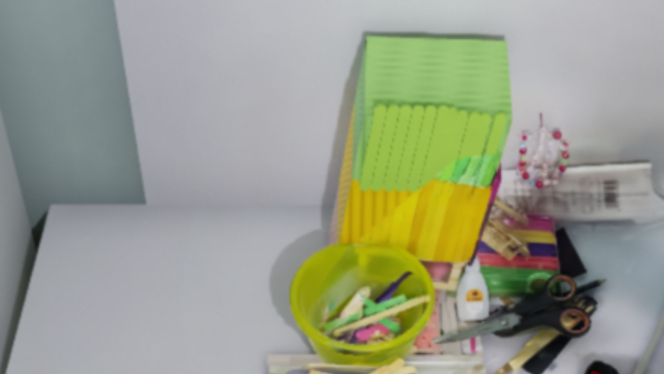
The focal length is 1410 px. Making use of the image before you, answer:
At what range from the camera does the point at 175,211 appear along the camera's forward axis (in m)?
1.46

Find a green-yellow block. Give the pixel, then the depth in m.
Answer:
(423, 187), 1.245 m

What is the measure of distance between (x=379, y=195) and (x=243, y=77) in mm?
180

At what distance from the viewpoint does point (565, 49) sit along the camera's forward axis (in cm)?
129.9

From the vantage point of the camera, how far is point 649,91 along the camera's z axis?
4.386ft

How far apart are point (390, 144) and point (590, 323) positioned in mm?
283

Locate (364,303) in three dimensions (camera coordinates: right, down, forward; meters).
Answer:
(0.030, 0.107, 1.300)

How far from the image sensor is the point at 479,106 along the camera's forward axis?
3.938ft

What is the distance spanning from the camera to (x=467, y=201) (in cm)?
125.8

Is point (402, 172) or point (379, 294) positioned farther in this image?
point (379, 294)

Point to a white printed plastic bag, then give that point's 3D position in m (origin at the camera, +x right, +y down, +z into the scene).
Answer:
(601,202), at (0.271, 0.016, 1.407)

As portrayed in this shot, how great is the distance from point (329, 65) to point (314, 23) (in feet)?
0.17

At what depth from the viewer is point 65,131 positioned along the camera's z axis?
138.8 centimetres

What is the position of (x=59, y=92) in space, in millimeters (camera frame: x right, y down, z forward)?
(-250, -87, 1350)

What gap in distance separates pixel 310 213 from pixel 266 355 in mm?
181

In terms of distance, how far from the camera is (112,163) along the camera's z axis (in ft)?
4.66

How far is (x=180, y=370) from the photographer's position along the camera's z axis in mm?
1324

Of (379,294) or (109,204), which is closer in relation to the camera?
(379,294)

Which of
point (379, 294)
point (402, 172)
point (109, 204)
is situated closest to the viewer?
point (402, 172)
